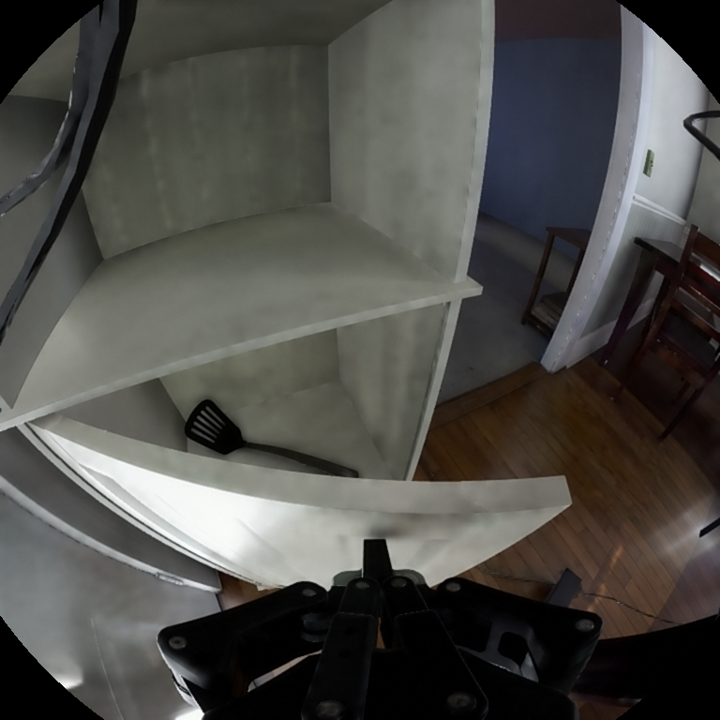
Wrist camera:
The lateral and vertical move bringing the gripper in line with the point at x=395, y=426 is 4.1 cm right and 3.8 cm up.
From the fingertips, the distance to the white cabinet door located at x=240, y=535 comes to 13.3 cm.
Compared with the jaws, the point at x=66, y=313 is off to the left.
In my own camera frame, to point at the point at x=66, y=313 I have to go up.
